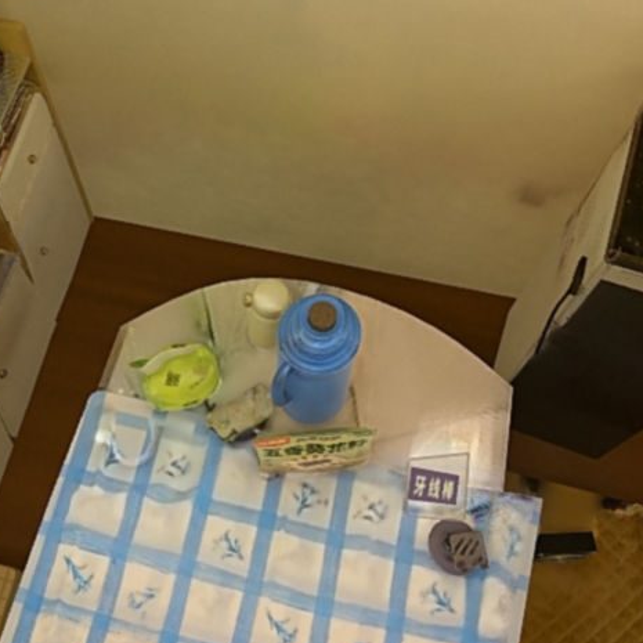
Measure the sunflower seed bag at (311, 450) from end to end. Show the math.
True span ≈ 18.0 cm
Edges: (258, 454), (368, 446)
Span in the image = √((368 − 258)² + (454 − 446)²) = 110 px
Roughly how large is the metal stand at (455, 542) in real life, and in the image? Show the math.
True span ≈ 9.4 cm
Edges: (451, 521), (462, 575)
Span in the image = √((462 − 451)² + (575 − 521)²) = 55 px
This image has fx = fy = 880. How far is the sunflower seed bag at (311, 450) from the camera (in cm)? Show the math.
Distance = focal length × true span ÷ span in the image = 880 × 18.0 ÷ 110 = 144.0 cm
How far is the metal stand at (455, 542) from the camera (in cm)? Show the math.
Distance = focal length × true span ÷ span in the image = 880 × 9.4 ÷ 55 = 150.4 cm
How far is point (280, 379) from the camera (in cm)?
136.3
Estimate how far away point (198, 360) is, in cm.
156.9
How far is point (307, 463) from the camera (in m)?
1.463
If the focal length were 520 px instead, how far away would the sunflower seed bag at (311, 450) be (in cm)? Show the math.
Distance = focal length × true span ÷ span in the image = 520 × 18.0 ÷ 110 = 85.1 cm
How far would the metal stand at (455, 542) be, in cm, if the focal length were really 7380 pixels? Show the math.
Distance = focal length × true span ÷ span in the image = 7380 × 9.4 ÷ 55 = 1261.3 cm
